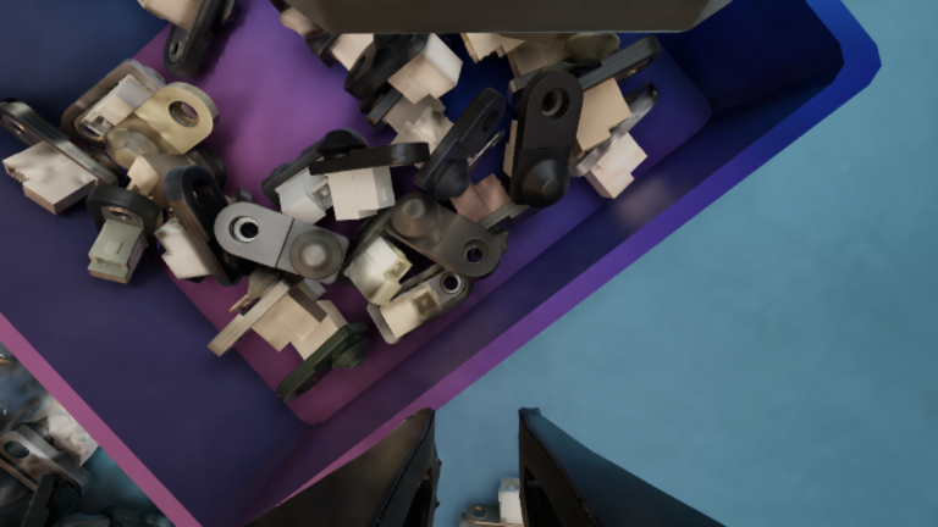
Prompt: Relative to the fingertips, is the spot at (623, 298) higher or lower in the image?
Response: Higher.

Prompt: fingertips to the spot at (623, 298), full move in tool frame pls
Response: Right by 0.069 m, up by 0.007 m, forward by 0.085 m.

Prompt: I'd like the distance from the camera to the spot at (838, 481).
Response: About 0.180 m.

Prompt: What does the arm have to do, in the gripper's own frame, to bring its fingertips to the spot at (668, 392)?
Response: Right by 0.092 m, down by 0.037 m, forward by 0.078 m.

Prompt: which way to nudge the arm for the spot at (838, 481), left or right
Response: Right.

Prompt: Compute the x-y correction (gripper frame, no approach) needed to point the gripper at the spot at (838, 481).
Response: Right by 0.172 m, down by 0.078 m.

